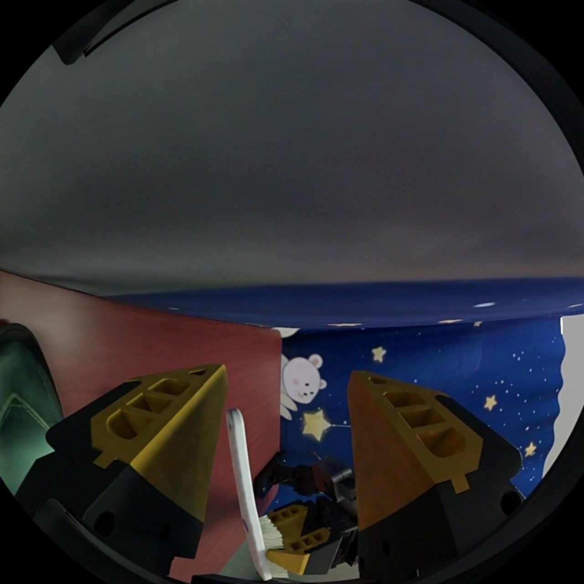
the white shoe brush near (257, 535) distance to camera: 12.6 cm
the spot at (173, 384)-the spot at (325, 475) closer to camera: the spot at (173, 384)
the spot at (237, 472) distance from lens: 14.6 cm
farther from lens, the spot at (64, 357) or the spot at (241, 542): the spot at (241, 542)
